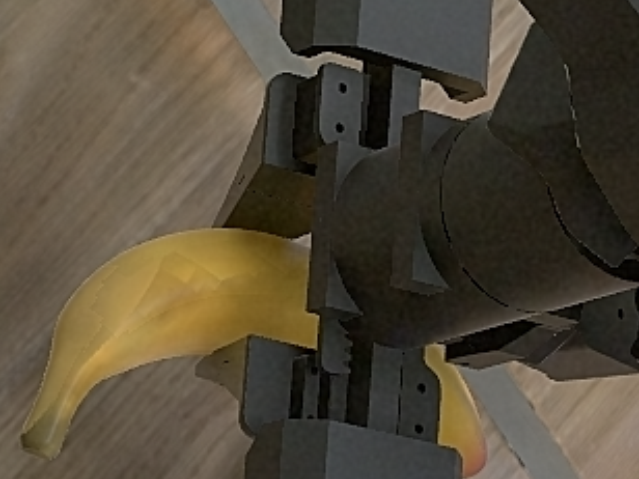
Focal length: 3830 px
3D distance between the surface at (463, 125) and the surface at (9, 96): 0.23 m
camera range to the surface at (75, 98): 1.24 m
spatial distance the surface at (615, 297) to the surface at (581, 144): 0.16 m
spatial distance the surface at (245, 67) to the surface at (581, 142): 0.36 m
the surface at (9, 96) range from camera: 1.22 m
